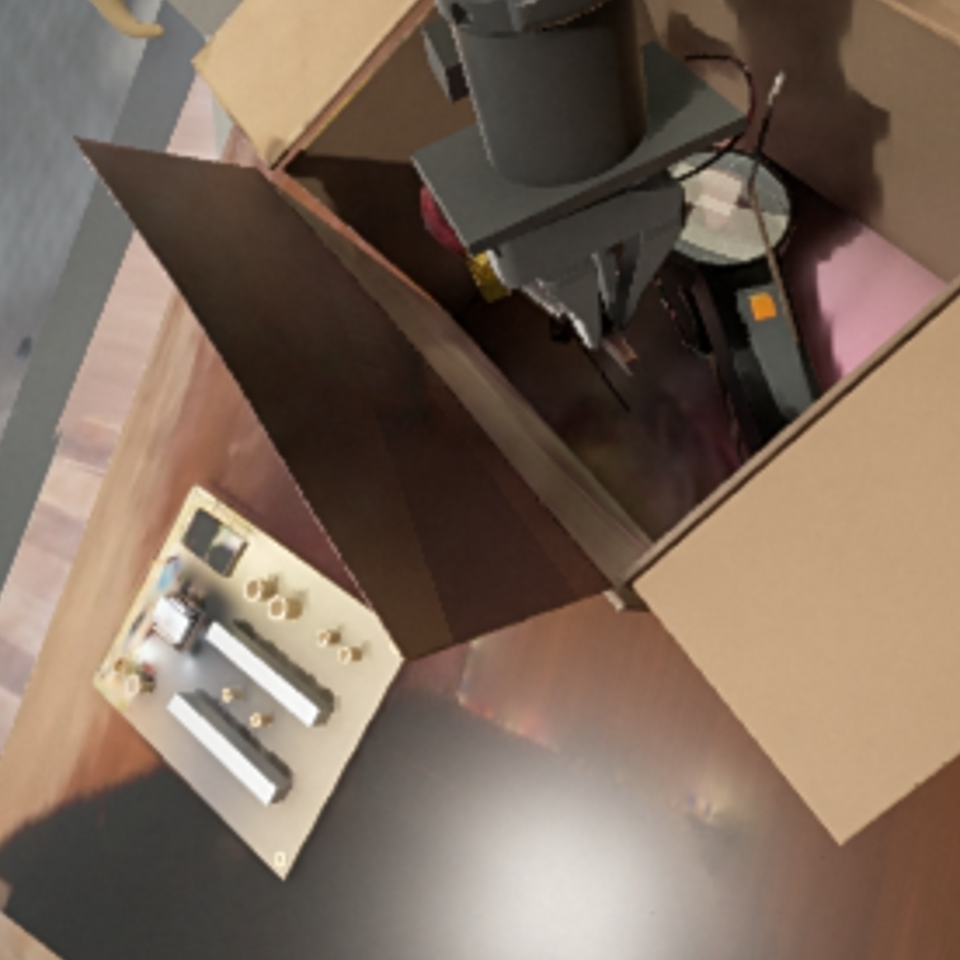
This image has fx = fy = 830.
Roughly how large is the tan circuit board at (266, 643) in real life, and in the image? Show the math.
True size ≈ 16.6 cm
Edge pixels: (177, 768), (316, 574)
Apparent size = √((316 − 177)² + (768 − 574)²) = 239 px
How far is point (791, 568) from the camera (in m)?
0.246
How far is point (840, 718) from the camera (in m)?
0.212
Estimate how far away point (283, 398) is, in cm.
27.3
